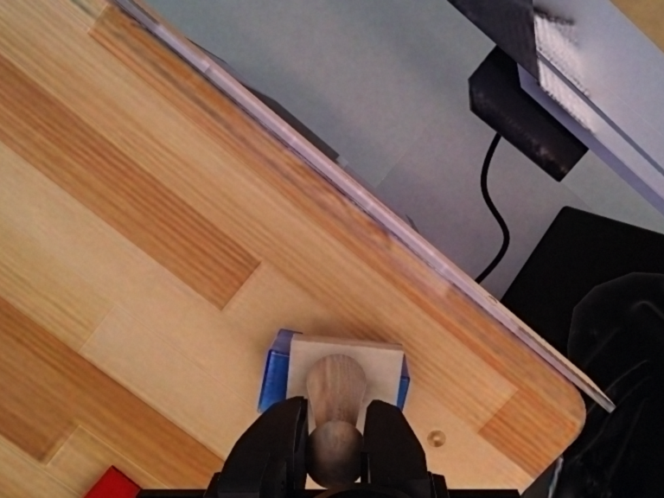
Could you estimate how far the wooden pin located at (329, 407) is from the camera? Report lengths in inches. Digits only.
7.1
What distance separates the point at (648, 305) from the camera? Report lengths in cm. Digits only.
39.8
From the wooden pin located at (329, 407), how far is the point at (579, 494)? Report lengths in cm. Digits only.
29.6
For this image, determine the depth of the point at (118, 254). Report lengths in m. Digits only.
0.251
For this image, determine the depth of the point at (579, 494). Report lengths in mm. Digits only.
379
